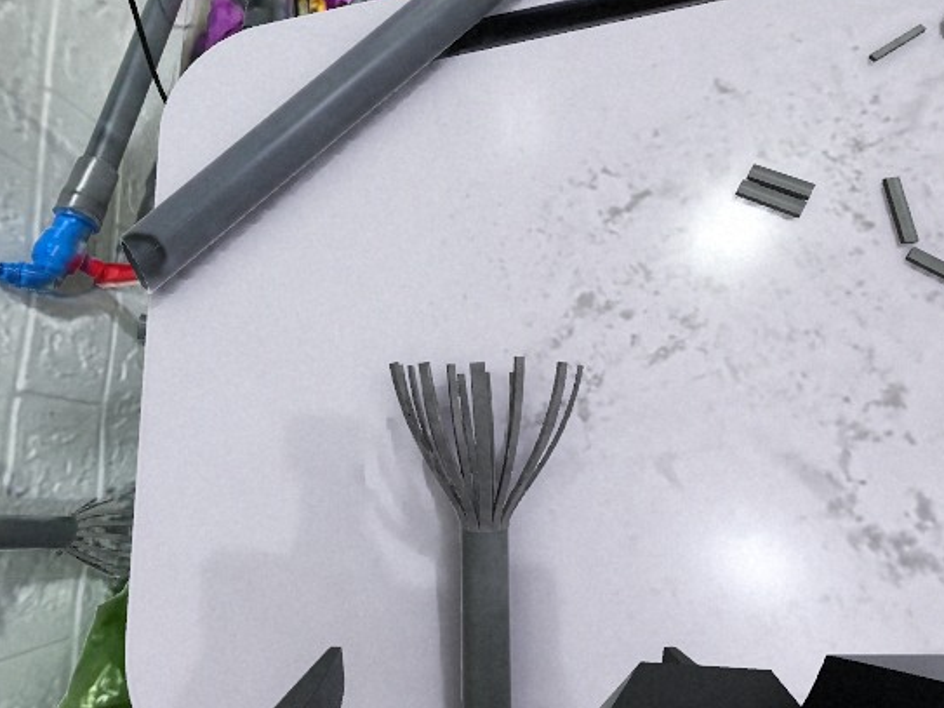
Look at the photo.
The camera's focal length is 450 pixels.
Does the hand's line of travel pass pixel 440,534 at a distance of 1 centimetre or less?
no
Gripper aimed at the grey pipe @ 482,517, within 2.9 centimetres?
yes
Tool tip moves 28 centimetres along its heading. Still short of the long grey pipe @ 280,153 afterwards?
no
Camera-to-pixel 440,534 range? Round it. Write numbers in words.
nineteen centimetres
